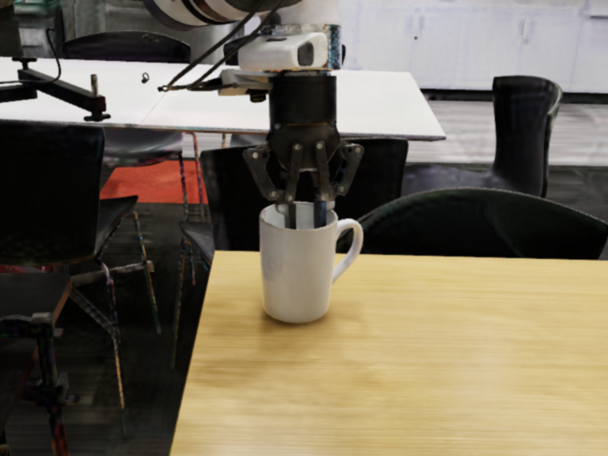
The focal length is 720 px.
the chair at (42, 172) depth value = 1.58 metres
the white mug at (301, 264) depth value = 0.80 metres
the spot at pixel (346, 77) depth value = 2.37 metres
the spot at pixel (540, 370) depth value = 0.77 metres
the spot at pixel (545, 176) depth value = 1.93 metres
